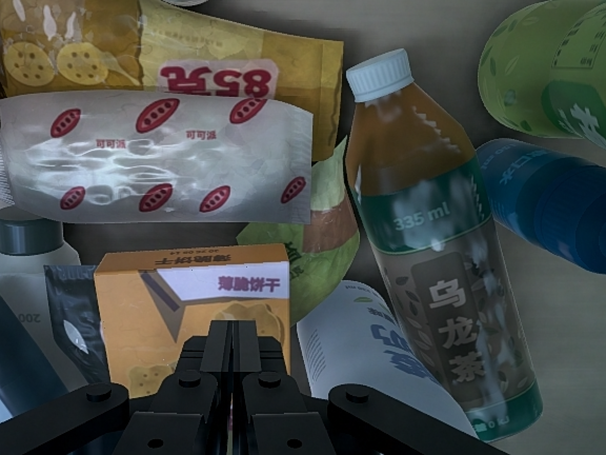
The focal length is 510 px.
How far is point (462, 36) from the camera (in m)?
0.28
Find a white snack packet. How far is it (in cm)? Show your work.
Location: (126, 150)
Opposite edges: (147, 222), (148, 91)
Size in the image = √((148 - 147)² + (222 - 91)²) = 131 px
True size ≈ 6.3 cm
Distance from the camera = focal length · true size / size in the image = 510 · 6.3 / 131 = 24.5 cm
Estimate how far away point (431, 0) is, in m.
0.27
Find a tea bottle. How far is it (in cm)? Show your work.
Location: (429, 218)
Opposite edges: (386, 286), (500, 245)
Size in the image = √((500 - 386)² + (286 - 245)²) = 121 px
True size ≈ 6.0 cm
Distance from the camera = focal length · true size / size in the image = 510 · 6.0 / 121 = 25.3 cm
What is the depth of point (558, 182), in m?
0.22
